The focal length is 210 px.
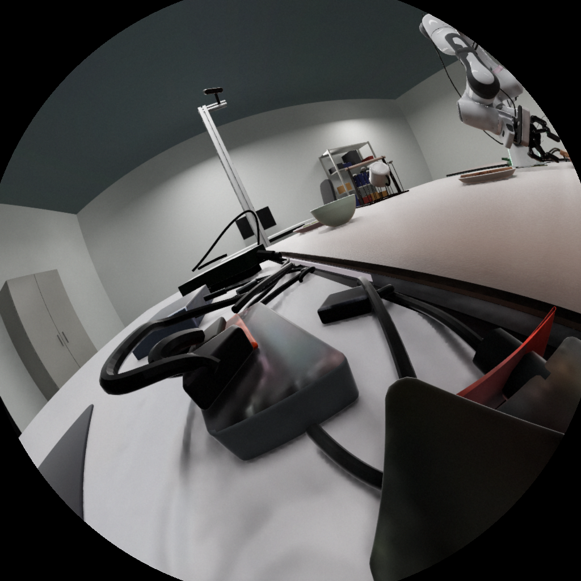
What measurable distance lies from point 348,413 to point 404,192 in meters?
0.965

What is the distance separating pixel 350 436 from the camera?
0.185 ft

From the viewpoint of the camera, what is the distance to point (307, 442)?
0.061 metres

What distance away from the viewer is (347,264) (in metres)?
0.185

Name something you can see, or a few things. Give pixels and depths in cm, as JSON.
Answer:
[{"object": "small black box", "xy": [354, 304], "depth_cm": 11.9}, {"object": "flat black box", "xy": [231, 271], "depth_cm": 39.3}, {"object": "dark grey box", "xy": [259, 378], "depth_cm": 7.0}, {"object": "white mug", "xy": [376, 168], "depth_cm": 71.1}, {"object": "green bowl", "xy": [334, 214], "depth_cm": 45.4}, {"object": "cup rack", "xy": [356, 187], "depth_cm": 79.0}]

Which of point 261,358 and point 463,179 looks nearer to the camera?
point 261,358

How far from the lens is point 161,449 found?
2.92 inches

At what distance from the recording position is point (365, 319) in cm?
11.7

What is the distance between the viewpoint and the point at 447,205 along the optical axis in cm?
23.8

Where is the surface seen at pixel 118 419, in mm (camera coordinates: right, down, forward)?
(-139, 104, 109)

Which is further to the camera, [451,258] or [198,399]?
[451,258]

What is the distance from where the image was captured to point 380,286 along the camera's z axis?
146 millimetres

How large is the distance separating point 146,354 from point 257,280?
19.3 centimetres

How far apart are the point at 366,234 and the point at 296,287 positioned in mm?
131

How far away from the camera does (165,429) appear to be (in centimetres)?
8.9

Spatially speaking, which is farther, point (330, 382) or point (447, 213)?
point (447, 213)

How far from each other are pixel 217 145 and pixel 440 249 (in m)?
0.935

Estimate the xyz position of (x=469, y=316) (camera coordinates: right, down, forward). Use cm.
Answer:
(8.5, 1.2, 7.6)
